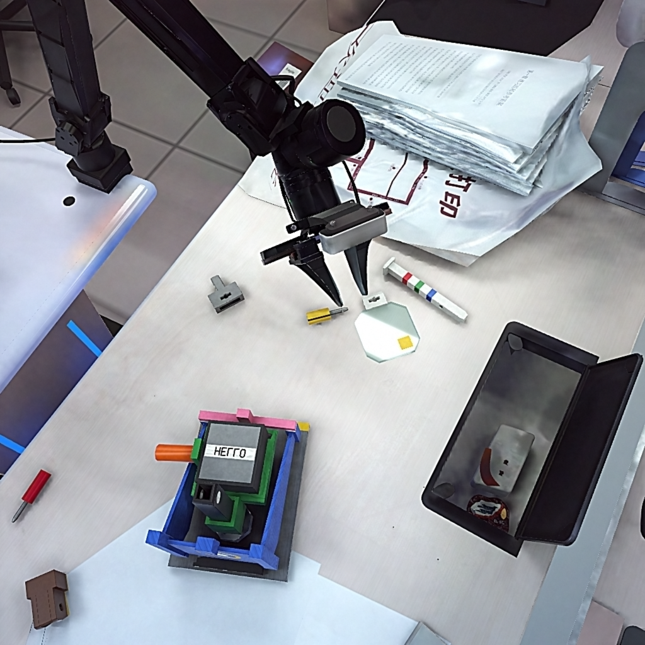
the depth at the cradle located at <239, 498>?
Measured from the camera, the cradle located at <239, 498> is 61.1 cm away.
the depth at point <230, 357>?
Measured from the camera, point <230, 357> is 77.1 cm away.
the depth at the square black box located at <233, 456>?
Measured from the camera, the square black box located at <233, 456> is 61.8 cm away.
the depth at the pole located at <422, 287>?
Measured from the camera, the pole located at <422, 287> is 78.0 cm away.
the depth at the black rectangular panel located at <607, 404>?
Measured from the camera, the black rectangular panel located at <607, 404> is 64.9 cm away.
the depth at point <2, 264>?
Measured from the camera, point <2, 264> is 88.0 cm away.
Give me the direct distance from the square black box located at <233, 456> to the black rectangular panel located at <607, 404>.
The real-world distance between the square black box located at <233, 456> and the black rectangular panel located at <607, 404> is approximately 40.9 cm.
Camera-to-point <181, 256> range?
Seen from the camera, point <181, 256> lies at a depth of 85.6 cm.
